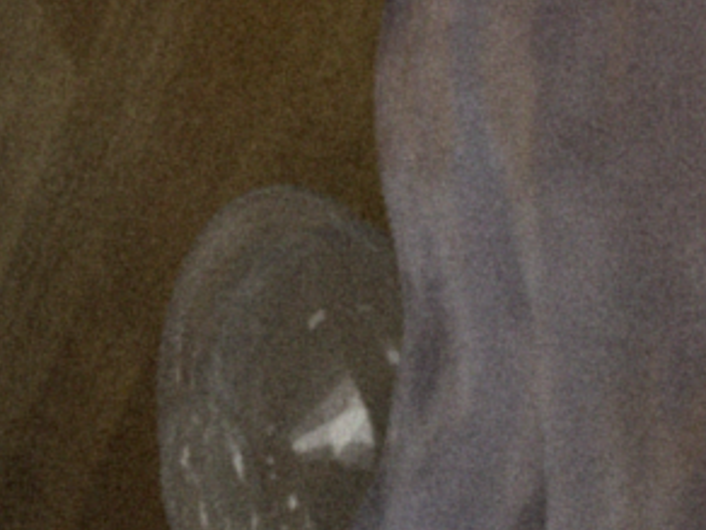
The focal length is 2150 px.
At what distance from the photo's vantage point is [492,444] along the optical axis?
24.5 centimetres

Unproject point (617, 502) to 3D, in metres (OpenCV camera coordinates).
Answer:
(0.020, 0.018, 0.165)

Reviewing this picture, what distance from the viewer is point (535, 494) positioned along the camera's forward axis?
0.219 m

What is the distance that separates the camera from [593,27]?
0.175 meters

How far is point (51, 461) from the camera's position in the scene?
462 mm

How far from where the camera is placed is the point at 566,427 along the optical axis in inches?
7.29

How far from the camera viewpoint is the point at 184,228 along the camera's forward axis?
0.402 m

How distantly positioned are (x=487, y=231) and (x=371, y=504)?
0.083 meters

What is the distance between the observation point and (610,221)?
17.0 centimetres

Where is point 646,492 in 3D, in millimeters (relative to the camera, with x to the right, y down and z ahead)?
(21, 16, 156)

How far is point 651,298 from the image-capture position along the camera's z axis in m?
0.162

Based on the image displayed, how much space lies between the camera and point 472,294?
239 mm

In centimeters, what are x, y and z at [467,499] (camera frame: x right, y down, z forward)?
(1.3, 2.7, 25.0)
